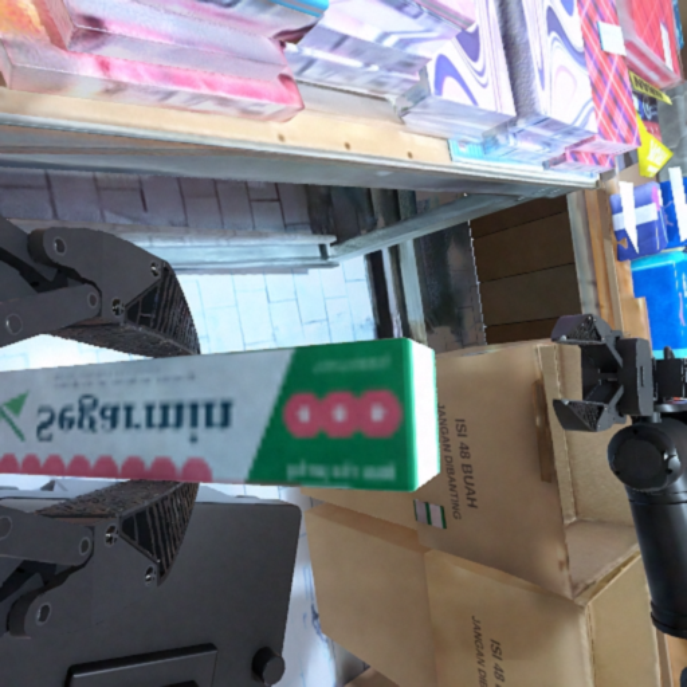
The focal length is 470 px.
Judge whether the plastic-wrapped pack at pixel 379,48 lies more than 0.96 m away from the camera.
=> Nope.
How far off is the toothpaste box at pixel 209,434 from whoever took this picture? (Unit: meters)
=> 0.157 m.
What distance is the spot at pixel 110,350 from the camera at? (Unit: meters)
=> 1.091 m.
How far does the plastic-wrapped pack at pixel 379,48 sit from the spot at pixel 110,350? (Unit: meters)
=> 0.917 m.
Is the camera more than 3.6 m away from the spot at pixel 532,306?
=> Nope.
